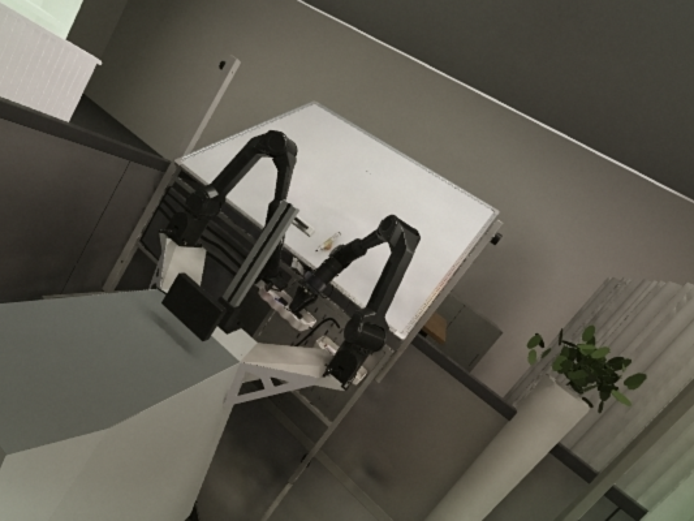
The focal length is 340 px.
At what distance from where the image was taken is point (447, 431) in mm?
1432

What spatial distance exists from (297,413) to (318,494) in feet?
1.104

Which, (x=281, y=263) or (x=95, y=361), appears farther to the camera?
(x=281, y=263)

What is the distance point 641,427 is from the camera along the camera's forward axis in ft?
5.120

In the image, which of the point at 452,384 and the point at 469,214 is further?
the point at 469,214

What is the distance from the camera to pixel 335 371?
824 millimetres

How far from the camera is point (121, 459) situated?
0.507 m

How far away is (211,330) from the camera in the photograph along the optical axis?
0.660 m

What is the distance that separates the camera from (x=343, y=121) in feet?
6.101

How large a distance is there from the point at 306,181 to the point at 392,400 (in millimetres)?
1019

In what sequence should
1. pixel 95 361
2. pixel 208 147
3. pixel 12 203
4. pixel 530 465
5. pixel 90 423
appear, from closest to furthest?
pixel 90 423 → pixel 95 361 → pixel 12 203 → pixel 530 465 → pixel 208 147

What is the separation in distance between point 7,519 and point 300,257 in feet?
3.044

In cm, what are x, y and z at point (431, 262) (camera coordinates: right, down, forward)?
(32.6, 0.7, 135.1)

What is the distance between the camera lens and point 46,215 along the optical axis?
3.848ft

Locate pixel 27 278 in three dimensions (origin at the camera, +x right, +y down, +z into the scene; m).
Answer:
(-1.208, 0.066, 1.253)

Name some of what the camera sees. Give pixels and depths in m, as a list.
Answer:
- white tray (307,319): 1.088 m

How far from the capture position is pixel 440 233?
1465 millimetres

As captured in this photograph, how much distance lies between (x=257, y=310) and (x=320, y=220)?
2.066ft
